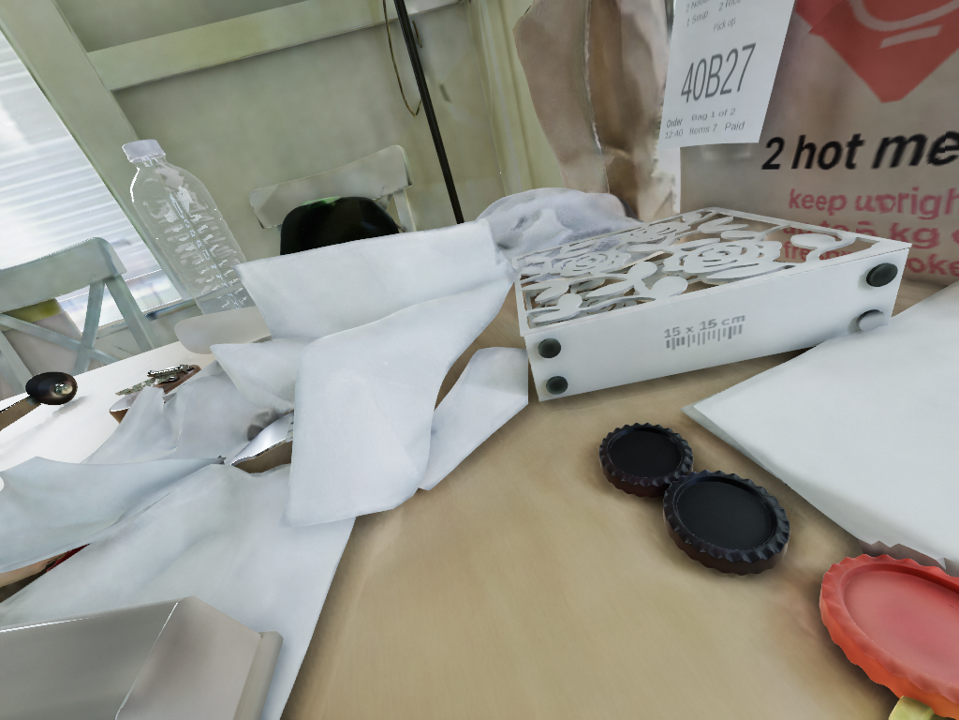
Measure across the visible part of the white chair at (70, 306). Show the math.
Real span: about 26.6 cm
Edge pixels: (52, 253), (89, 360)
Span in the image = sqrt((89 - 52)^2 + (360 - 253)^2) = 113 px
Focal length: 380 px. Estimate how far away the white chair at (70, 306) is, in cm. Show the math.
Depth = focal length * real span / span in the image = 380 * 26.6 / 113 = 89.5 cm
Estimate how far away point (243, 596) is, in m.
0.136
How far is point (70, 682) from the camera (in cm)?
8.2
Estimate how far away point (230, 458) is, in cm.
20.6
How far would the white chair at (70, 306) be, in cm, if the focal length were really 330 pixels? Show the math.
Depth = focal length * real span / span in the image = 330 * 26.6 / 113 = 77.7 cm
